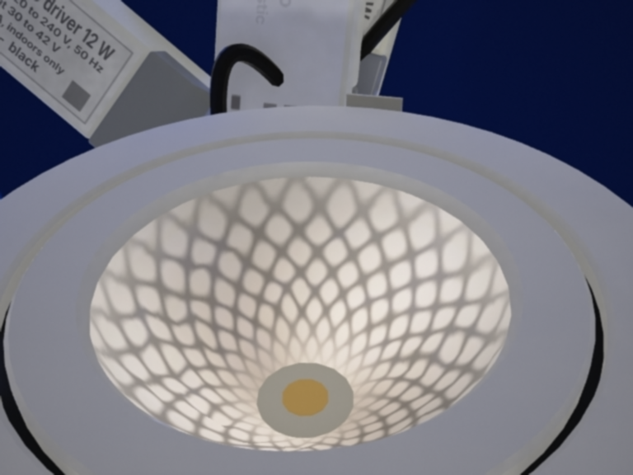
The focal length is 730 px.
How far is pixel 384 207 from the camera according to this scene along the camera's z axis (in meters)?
0.10

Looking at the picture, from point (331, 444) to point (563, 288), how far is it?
1.20 inches

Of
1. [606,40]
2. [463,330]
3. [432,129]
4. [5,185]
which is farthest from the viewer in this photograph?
[5,185]

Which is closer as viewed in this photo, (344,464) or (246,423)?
(344,464)

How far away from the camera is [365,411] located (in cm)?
8.9

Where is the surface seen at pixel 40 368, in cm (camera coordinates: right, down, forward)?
(-2.6, 1.2, 7.0)

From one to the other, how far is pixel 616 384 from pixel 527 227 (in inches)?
0.98

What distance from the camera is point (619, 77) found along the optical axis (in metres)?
0.19

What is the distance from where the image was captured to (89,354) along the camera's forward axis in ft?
0.24

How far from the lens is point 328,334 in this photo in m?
0.10

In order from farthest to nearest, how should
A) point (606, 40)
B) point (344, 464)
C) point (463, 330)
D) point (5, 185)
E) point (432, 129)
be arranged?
point (5, 185), point (606, 40), point (432, 129), point (463, 330), point (344, 464)

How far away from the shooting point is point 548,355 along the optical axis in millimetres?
70

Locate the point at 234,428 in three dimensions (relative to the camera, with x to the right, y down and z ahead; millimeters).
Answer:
(-9, 22, 84)

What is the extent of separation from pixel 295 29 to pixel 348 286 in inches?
3.03

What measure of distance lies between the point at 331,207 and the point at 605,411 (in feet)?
0.16

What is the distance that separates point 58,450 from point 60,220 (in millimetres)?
37

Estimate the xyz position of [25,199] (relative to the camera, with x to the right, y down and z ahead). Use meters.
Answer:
(-0.038, -0.005, 0.095)

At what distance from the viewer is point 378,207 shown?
0.10m

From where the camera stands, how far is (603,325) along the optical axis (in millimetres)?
76

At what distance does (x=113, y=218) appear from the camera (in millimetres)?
90

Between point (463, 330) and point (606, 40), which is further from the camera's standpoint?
point (606, 40)

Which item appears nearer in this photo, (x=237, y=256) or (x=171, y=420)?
(x=171, y=420)
